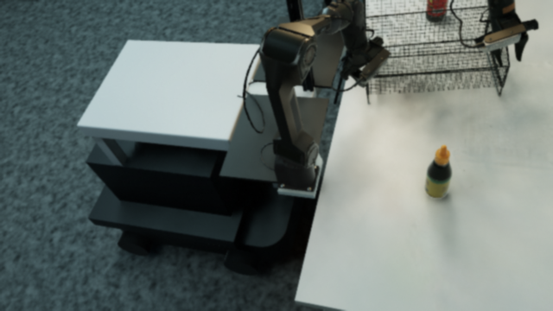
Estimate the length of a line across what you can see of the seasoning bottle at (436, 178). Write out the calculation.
Actual span ≈ 5.5 cm
Edges: (426, 177), (450, 181)
Span in pixels = sqrt((450 - 426)^2 + (181 - 177)^2) = 24 px
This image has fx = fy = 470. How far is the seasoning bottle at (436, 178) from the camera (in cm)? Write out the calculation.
Distance = focal length * actual span / span in pixels = 470 * 5.5 / 24 = 107.7 cm
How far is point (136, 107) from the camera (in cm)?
148.3
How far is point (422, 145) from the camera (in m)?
1.23
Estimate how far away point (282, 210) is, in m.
1.83
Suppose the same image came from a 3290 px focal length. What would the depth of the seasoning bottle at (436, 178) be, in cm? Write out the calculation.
Distance = focal length * actual span / span in pixels = 3290 * 5.5 / 24 = 754.0 cm
